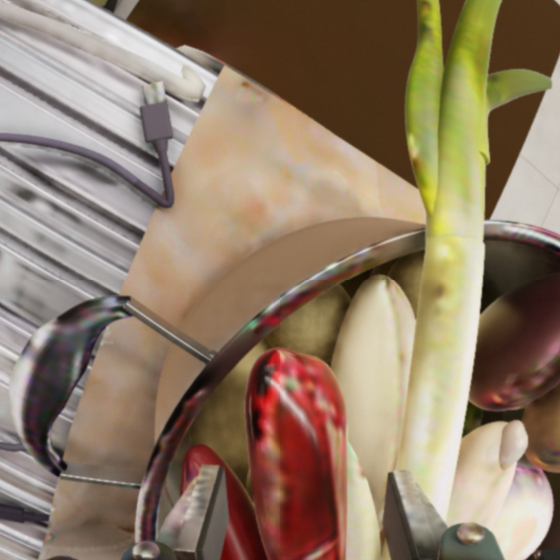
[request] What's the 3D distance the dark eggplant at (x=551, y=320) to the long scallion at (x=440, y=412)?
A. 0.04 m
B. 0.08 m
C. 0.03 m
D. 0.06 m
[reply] D
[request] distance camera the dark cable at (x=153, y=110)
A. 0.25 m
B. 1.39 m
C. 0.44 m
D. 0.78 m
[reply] A
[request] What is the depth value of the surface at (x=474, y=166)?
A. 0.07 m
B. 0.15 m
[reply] B
